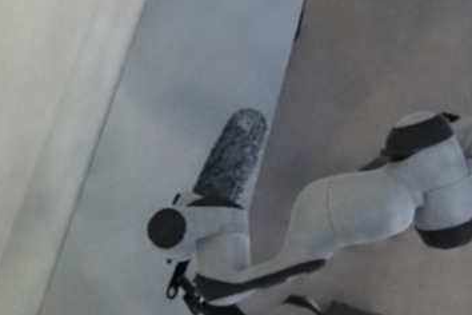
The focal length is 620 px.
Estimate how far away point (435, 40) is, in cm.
261.5
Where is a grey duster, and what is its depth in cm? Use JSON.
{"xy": [240, 142], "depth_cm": 139.3}
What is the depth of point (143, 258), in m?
1.46
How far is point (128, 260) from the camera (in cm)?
145.5
